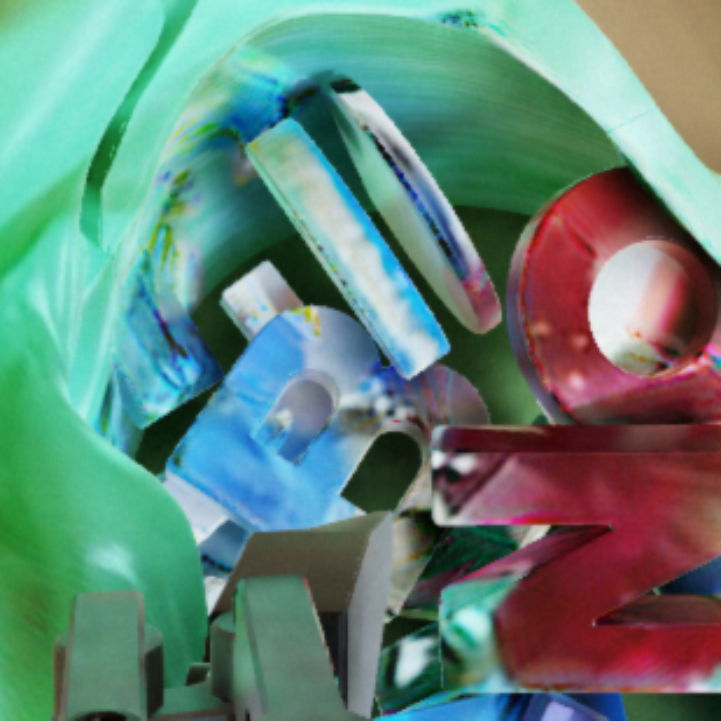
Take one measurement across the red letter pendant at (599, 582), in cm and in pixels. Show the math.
Real span ≈ 4.2 cm
Endpoints: (599, 424), (599, 693)
Span in the image = 693 - 424 = 269 px
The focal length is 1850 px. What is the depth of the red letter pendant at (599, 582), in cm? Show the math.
Depth = focal length · real span / span in the image = 1850 · 4.2 / 269 = 28.9 cm
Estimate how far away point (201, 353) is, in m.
0.293
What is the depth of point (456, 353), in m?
0.317
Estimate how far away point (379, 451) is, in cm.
30.9
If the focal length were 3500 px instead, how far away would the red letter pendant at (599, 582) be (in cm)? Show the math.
Depth = focal length · real span / span in the image = 3500 · 4.2 / 269 = 54.6 cm
